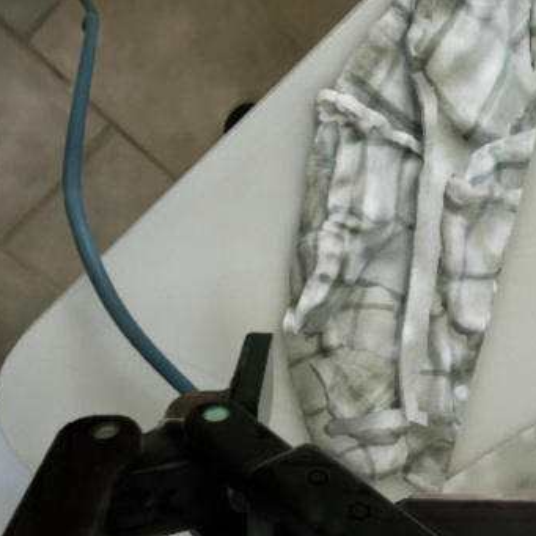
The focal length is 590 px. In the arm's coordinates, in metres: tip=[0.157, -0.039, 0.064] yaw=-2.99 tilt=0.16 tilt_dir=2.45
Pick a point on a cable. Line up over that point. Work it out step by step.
Cable: at (76, 121)
Where the gripper would land: (356, 198)
Error right in the picture ≈ -0.148 m
Error up in the picture ≈ 0.013 m
Picture right, in the arm's axes = (cos(yaw), sin(yaw)) = (cos(-2.99), sin(-2.99)) = (-0.989, -0.151)
Picture up, in the arm's axes = (-sin(yaw), cos(yaw)) = (0.151, -0.989)
Move = error right × picture right + error up × picture up = -0.148 × (-0.989, -0.151) + 0.013 × (0.151, -0.989) = (0.148, 0.009) m
Goal = tip + move = (0.157, -0.039) + (0.148, 0.009) = (0.305, -0.030) m
Distance to move = √(0.148² + 0.009²) = 0.148 m
Lined up before the move (within 0.02 m)? 0.148 ≥ 0.02, so no
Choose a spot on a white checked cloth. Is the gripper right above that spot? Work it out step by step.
White checked cloth: at (492, 27)
Where the gripper would land: (356, 198)
Error right in the picture ≈ 0.055 m
Error up in the picture ≈ 0.079 m
Picture right, in the arm's axes = (cos(yaw), sin(yaw)) = (cos(-2.99), sin(-2.99)) = (-0.989, -0.151)
Picture up, in the arm's axes = (-sin(yaw), cos(yaw)) = (0.151, -0.989)
Move = error right × picture right + error up × picture up = 0.055 × (-0.989, -0.151) + 0.079 × (0.151, -0.989) = (-0.042, -0.086) m
Goal = tip + move = (0.157, -0.039) + (-0.042, -0.086) = (0.115, -0.125) m
Distance to move = √((-0.042)² + (-0.086)²) = 0.096 m
Lined up (within 0.02 m)? 0.096 ≥ 0.02, so no
